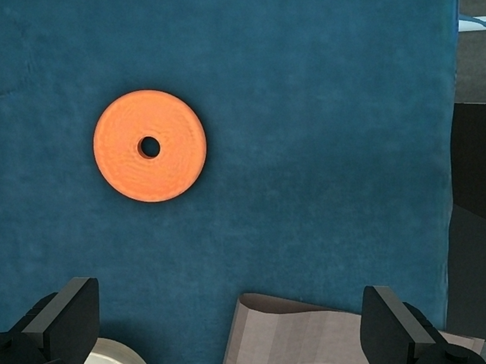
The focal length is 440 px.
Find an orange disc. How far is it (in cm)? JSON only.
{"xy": [126, 159], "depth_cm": 33.8}
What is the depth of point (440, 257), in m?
0.367
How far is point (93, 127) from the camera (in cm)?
34.7
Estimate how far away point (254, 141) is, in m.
0.349
